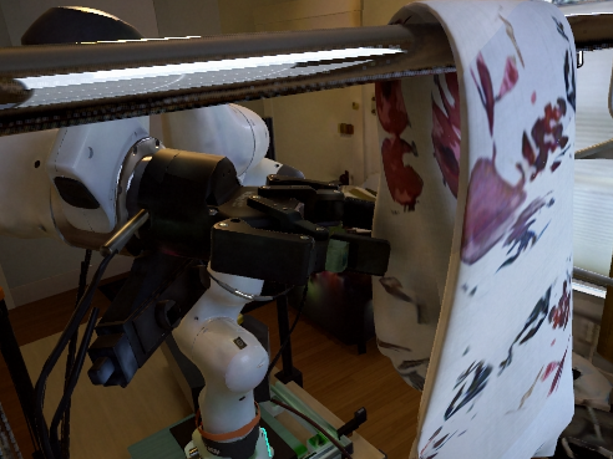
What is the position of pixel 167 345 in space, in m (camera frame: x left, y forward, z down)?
(0.394, 1.356, 0.330)

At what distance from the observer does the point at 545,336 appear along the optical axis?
26.1 cm

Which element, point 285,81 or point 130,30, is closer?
point 285,81

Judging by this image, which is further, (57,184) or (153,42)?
(57,184)

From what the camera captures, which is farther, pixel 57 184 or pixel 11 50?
pixel 57 184

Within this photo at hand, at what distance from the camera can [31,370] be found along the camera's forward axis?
155.8 cm

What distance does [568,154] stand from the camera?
0.759 ft

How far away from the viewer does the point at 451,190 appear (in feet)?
0.975

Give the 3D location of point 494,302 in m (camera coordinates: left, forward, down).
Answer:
(-0.086, 0.219, 0.034)

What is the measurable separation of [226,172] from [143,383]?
1305 millimetres

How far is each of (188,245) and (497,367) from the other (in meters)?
0.200

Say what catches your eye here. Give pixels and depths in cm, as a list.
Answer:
- chrome clothes rack (203,62): 15.2 cm
- patterned cloth (434,315): 32.4 cm

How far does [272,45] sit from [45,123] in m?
0.076

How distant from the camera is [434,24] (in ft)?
0.712

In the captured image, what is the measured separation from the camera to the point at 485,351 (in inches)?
9.06

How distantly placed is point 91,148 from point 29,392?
1.095 meters

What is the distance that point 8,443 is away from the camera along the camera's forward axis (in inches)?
5.83

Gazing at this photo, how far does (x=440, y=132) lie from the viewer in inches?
11.24
